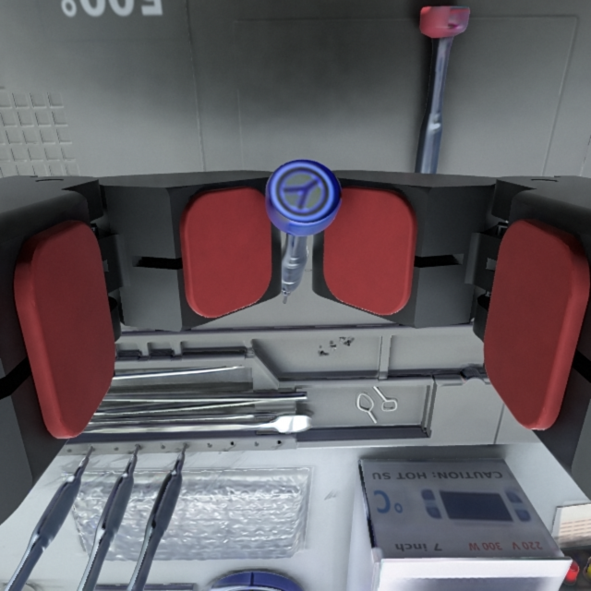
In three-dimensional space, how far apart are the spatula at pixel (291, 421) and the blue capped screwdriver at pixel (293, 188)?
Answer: 0.199 meters
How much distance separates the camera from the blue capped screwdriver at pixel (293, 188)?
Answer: 0.111 meters
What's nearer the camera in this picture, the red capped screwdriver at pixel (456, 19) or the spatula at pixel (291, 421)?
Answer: the red capped screwdriver
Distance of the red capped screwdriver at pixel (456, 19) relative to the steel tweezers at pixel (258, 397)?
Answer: 0.213 meters
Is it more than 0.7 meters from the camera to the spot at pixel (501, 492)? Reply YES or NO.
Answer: NO
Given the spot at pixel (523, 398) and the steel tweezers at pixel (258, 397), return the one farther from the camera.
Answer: the steel tweezers at pixel (258, 397)
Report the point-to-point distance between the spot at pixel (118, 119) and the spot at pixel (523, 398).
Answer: 0.207 meters
